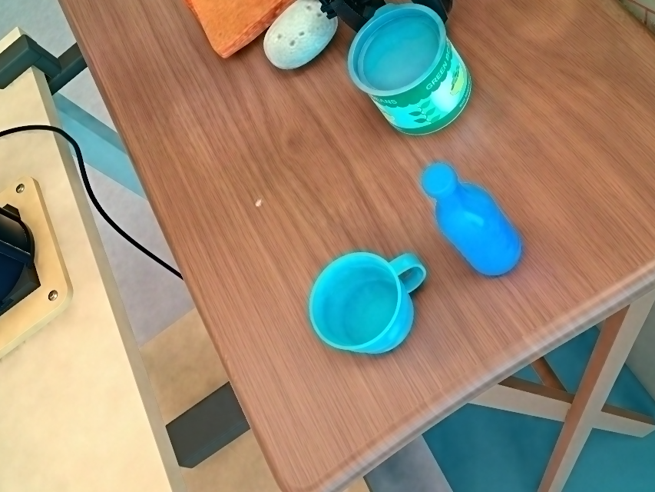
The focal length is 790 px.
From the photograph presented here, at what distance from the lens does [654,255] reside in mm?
427

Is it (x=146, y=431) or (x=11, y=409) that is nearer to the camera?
(x=146, y=431)

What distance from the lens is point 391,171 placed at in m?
0.52

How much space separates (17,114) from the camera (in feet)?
2.42

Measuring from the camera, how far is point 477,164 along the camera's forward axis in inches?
19.55

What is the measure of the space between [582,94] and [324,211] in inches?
7.18

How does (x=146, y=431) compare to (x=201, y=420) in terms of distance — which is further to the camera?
(x=201, y=420)

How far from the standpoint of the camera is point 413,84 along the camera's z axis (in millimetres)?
471

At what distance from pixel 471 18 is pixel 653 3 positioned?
0.398 ft

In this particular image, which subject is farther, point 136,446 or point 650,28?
point 136,446

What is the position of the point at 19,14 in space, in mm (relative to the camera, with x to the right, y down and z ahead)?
(-793, -595, 2052)

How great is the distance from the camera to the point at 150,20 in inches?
27.23

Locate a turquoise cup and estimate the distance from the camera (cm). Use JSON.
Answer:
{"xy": [353, 307], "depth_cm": 49.6}

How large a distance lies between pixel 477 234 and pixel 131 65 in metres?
0.40

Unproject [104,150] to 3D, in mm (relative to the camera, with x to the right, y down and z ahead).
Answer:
(-251, -108, 896)

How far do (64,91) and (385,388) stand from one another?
62.75 inches

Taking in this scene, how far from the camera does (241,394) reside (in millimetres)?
518

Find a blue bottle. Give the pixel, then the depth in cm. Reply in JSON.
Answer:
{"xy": [491, 256], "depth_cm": 43.6}

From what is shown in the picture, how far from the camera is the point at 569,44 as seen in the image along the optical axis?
0.50 m
